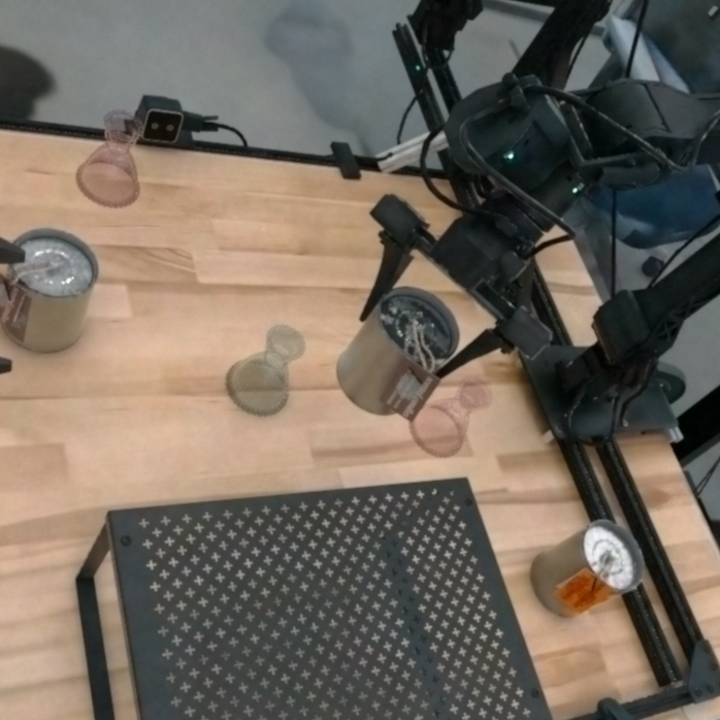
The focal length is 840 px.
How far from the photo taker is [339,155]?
112.8cm

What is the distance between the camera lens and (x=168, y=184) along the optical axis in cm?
98.2

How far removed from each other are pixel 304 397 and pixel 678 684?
516mm

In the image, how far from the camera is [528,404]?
1039 mm

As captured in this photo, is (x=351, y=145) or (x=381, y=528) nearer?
(x=381, y=528)

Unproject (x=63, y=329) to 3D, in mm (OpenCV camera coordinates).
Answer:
(-273, -28, 775)

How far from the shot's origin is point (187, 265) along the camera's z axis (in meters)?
0.93

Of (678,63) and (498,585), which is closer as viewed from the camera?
(498,585)

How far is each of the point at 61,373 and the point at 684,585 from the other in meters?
0.74

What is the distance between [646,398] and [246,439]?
0.55 meters

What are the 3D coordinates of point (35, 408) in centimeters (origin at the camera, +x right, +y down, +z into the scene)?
(-29.6, 4.5, 76.3)

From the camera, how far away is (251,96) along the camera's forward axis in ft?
7.96

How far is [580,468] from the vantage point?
0.99 m

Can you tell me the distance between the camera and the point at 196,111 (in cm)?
229.4

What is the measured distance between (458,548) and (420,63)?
0.85 meters

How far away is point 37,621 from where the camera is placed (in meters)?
0.66

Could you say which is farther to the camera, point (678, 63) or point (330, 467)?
point (678, 63)
